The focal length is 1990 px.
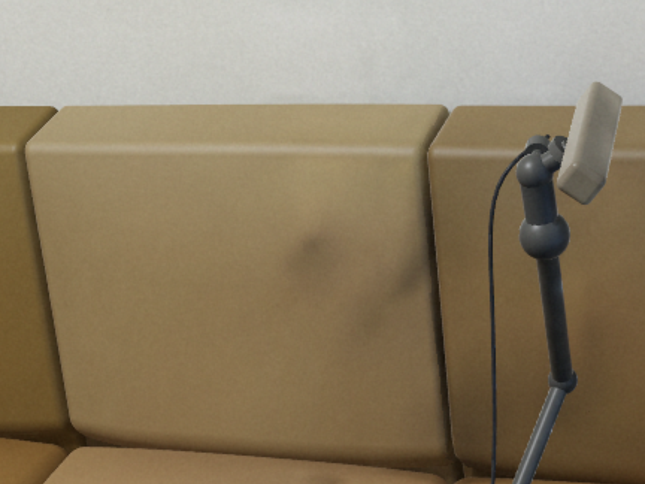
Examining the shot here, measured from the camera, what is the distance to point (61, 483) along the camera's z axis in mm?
2787

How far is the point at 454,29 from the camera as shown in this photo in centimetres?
260.9

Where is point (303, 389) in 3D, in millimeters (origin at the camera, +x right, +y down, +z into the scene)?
(-26, 201, 2722)

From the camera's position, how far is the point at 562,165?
1631 millimetres

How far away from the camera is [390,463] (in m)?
2.748

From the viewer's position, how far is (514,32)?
2.585 metres

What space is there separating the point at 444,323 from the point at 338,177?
0.240 meters

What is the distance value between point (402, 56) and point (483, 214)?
25.5 centimetres

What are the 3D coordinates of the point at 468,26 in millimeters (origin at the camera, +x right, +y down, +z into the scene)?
(186, -278, 2601)

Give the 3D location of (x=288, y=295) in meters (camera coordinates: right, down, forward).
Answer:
(-0.045, 0.071, 2.674)

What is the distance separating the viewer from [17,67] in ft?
9.361

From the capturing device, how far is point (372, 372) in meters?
2.682

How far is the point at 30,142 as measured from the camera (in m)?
2.750

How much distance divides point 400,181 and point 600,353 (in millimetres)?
335

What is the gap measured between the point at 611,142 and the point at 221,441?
125.7 centimetres

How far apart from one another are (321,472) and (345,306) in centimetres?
24.2

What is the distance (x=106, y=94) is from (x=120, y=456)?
51.8cm

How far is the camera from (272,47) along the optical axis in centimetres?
270.5
